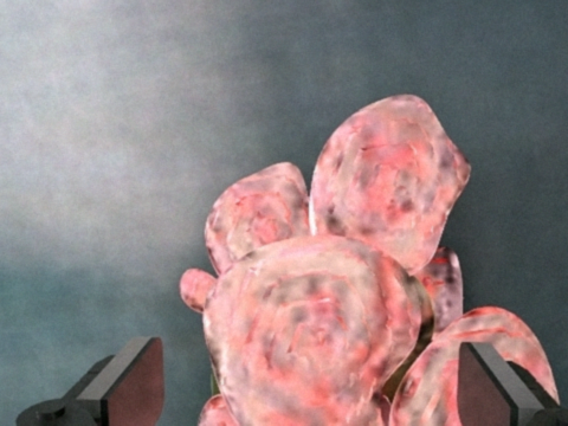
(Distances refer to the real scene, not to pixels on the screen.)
How distant is the spot at pixel column 310, row 163 from the spot at pixel column 160, row 376? Answer in a sentence.
Answer: The 3D distance between the spot at pixel column 160, row 376 and the spot at pixel column 310, row 163 comes to 0.128 metres.
Compute the depth of the spot at pixel column 310, row 163 in camera coordinates. Answer in a sentence.
Answer: The estimated depth of the spot at pixel column 310, row 163 from the camera is 0.243 metres.
nearer the camera? the spot at pixel column 4, row 340 or the spot at pixel column 324, row 362
Answer in a sentence.
Answer: Depth-wise, of the spot at pixel column 4, row 340 and the spot at pixel column 324, row 362, the nearer is the spot at pixel column 324, row 362.
Where along the depth axis is the spot at pixel column 160, row 376, counting from the camera? Answer in a sentence.
Answer: Relative to the camera, the spot at pixel column 160, row 376 sits at a depth of 0.144 metres.
For this photo, is the spot at pixel column 111, row 312 or the spot at pixel column 123, row 368 closer to the camera? Answer in a sentence.
Answer: Between the spot at pixel column 111, row 312 and the spot at pixel column 123, row 368, the one closer to the camera is the spot at pixel column 123, row 368.
